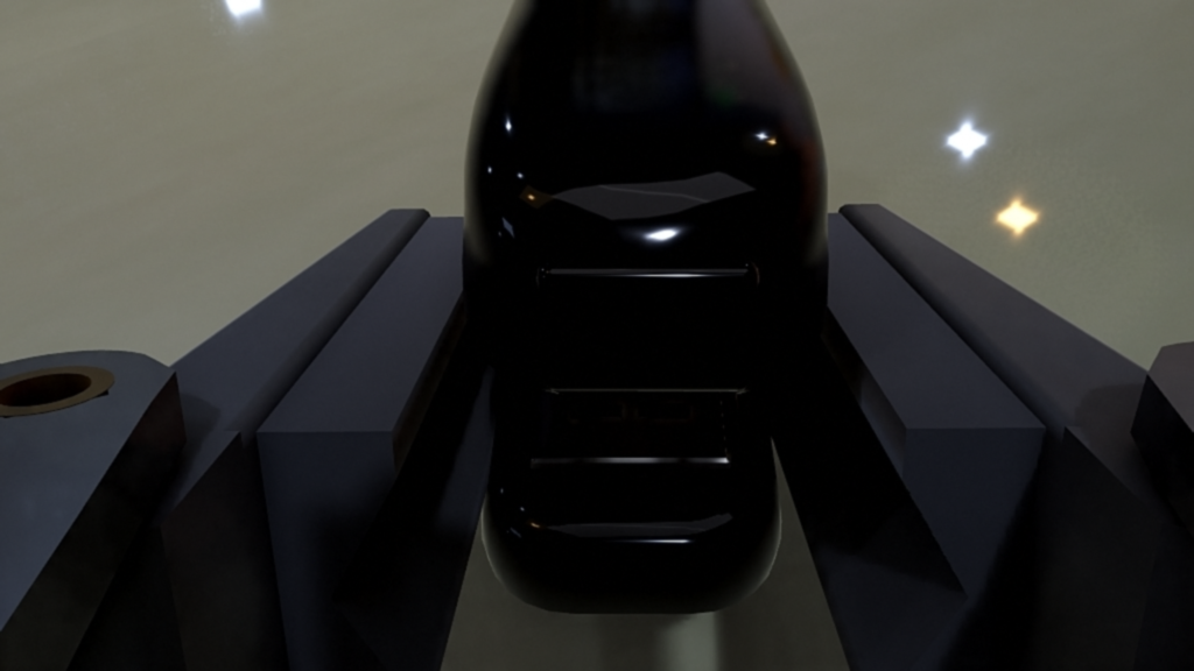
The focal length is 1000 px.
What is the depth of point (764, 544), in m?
0.090
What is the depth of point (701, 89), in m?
0.065
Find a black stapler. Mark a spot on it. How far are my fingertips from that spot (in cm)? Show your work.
Where the fingertips would meet: pixel (634, 314), depth ≈ 10.8 cm
Black stapler: pixel (631, 178), depth ≈ 5.8 cm
Forward = object depth - fingertip depth = 5.8 - 10.8 = -5.0 cm
Right of the fingertips ≈ -0.2 cm
Down from the fingertips ≈ -0.7 cm
Straight-line distance = √(forward² + right² + down²) = √((-5.0)² + (-0.2)² + (-0.7)²) = 5.1 cm
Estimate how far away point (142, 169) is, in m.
0.211
